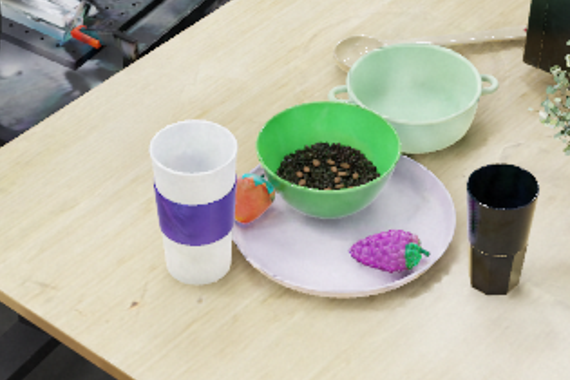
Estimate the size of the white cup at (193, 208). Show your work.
Actual size ≈ 17.4 cm
Opposite edges: (193, 119), (193, 283)
Apparent size = 283 - 119 = 164 px
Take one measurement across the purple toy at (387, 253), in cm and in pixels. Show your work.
Actual size ≈ 6.7 cm
Opposite edges: (361, 262), (421, 242)
Apparent size = √((421 - 361)² + (262 - 242)²) = 63 px
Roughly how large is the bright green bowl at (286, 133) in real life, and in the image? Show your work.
Actual size ≈ 15.2 cm
Opposite edges: (258, 160), (398, 160)
Apparent size = 398 - 258 = 140 px
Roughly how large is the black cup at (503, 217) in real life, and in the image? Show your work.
Actual size ≈ 13.9 cm
Opposite edges: (503, 163), (503, 294)
Apparent size = 294 - 163 = 131 px
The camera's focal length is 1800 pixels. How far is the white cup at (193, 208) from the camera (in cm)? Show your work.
Depth = focal length × actual size / apparent size = 1800 × 17.4 / 164 = 191.0 cm
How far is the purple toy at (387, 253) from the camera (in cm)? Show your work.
Depth = focal length × actual size / apparent size = 1800 × 6.7 / 63 = 191.4 cm
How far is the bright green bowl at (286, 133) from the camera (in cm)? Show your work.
Depth = focal length × actual size / apparent size = 1800 × 15.2 / 140 = 195.4 cm
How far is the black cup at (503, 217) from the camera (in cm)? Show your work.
Depth = focal length × actual size / apparent size = 1800 × 13.9 / 131 = 191.0 cm
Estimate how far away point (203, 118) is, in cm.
210.7
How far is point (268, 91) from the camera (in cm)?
214.5
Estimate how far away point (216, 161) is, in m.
1.866
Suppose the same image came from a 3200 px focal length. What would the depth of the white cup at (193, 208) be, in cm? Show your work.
Depth = focal length × actual size / apparent size = 3200 × 17.4 / 164 = 339.5 cm
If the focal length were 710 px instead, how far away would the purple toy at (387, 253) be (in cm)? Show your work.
Depth = focal length × actual size / apparent size = 710 × 6.7 / 63 = 75.5 cm
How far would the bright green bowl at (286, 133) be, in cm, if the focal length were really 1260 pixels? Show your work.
Depth = focal length × actual size / apparent size = 1260 × 15.2 / 140 = 136.8 cm
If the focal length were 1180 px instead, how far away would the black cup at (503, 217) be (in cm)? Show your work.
Depth = focal length × actual size / apparent size = 1180 × 13.9 / 131 = 125.2 cm
